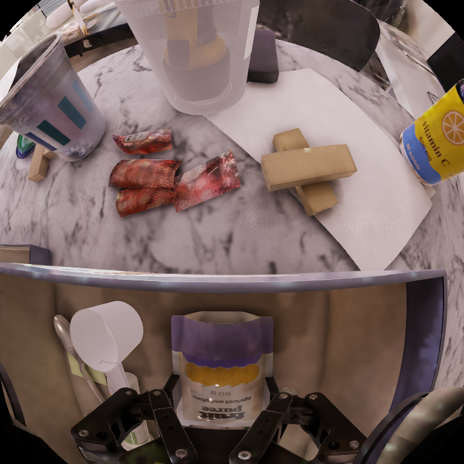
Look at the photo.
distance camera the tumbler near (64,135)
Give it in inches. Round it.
That's 5 inches.

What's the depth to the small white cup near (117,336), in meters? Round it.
0.11 meters.

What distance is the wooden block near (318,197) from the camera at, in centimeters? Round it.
Estimated at 15 centimeters.

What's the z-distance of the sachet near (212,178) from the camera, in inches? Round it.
Looks like 7 inches.

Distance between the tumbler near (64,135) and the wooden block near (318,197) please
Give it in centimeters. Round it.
About 23 centimeters.

